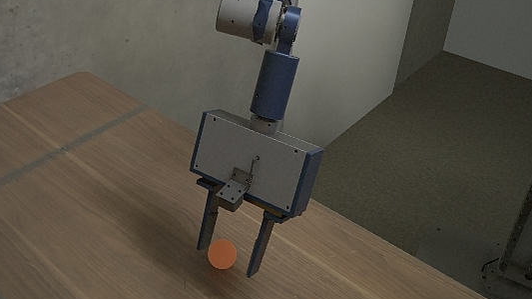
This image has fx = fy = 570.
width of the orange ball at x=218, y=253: 4 centimeters
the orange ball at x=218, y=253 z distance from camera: 81 centimeters
